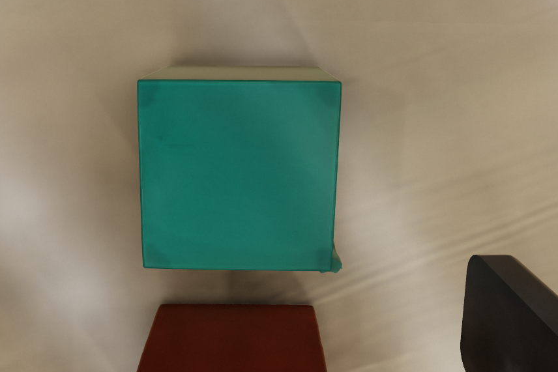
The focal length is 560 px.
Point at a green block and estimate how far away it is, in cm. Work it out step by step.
Pixel: (254, 189)
Opposite edges: (239, 65), (239, 270)
Apparent size = 270 − 65 = 205 px
True size ≈ 5.0 cm
Depth = focal length × true size / apparent size = 560 × 5.0 / 205 = 13.7 cm
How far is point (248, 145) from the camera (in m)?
0.122
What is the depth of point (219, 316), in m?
0.172
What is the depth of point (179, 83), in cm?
11.9
